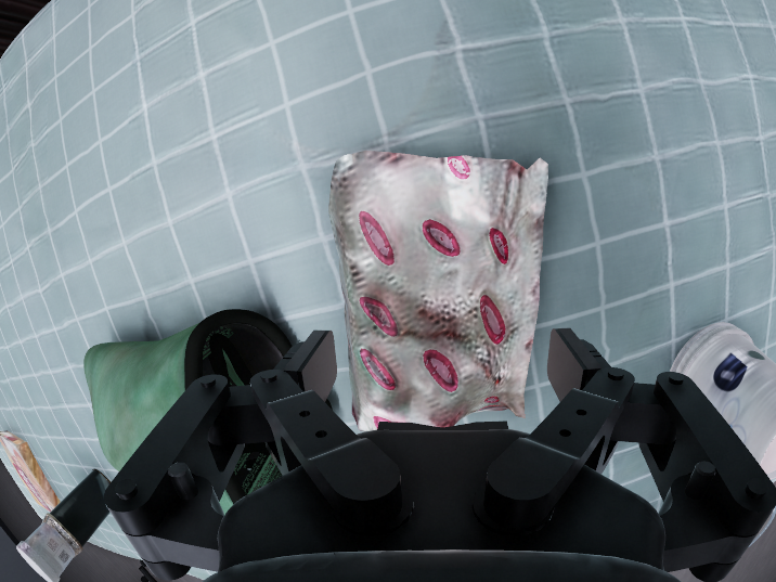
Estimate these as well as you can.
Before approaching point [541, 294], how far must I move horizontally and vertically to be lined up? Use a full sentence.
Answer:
Centering the claw on point [541, 294] means moving it 5.5 centimeters right and 0.5 centimeters up.
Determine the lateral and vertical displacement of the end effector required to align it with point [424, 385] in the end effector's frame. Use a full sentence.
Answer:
Centering the claw on point [424, 385] means moving it 0.8 centimeters left and 3.5 centimeters down.
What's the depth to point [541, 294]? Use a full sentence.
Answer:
Judging by eye, point [541, 294] is 20.5 centimeters from the camera.
